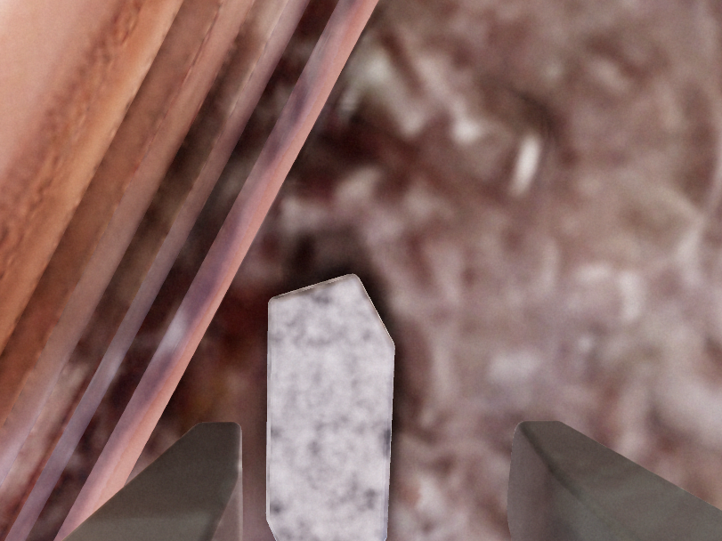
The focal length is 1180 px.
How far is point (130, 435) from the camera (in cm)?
13.5
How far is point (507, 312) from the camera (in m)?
0.14
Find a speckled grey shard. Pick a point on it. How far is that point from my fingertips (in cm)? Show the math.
Where the fingertips would meet: pixel (376, 474), depth: about 11.3 cm
Speckled grey shard: pixel (335, 427), depth: about 13.1 cm
Forward = object depth - fingertip depth = 13.1 - 11.3 = 1.8 cm
Right of the fingertips: about -0.4 cm
Down from the fingertips: about -0.4 cm
Straight-line distance = sqrt(forward^2 + right^2 + down^2) = sqrt(1.8^2 + (-0.4)^2 + (-0.4)^2) = 1.9 cm
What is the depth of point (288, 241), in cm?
13.6
